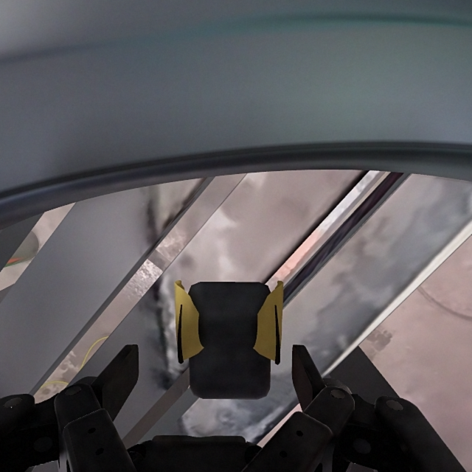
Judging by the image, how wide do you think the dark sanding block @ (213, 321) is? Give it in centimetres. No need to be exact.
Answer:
Approx. 6 centimetres.
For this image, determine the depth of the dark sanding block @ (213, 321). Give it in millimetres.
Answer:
Approx. 145 millimetres.
